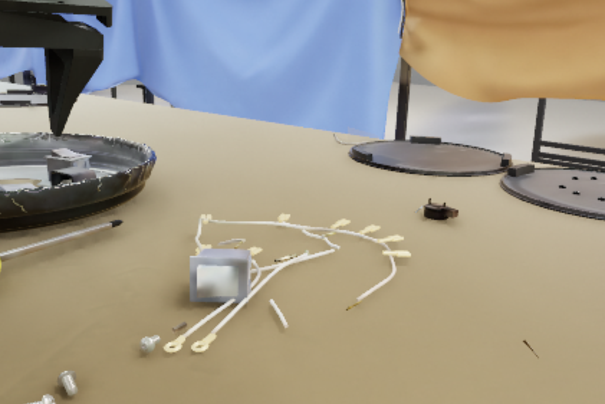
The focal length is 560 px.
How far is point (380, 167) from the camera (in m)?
0.636
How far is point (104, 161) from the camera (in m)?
0.565
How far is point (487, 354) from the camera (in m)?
0.262
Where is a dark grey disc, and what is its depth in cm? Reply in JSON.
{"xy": [414, 161], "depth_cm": 67.5}
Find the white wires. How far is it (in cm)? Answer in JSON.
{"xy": [318, 229], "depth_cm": 40.6}
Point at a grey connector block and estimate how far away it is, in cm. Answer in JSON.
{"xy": [222, 269], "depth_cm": 29.3}
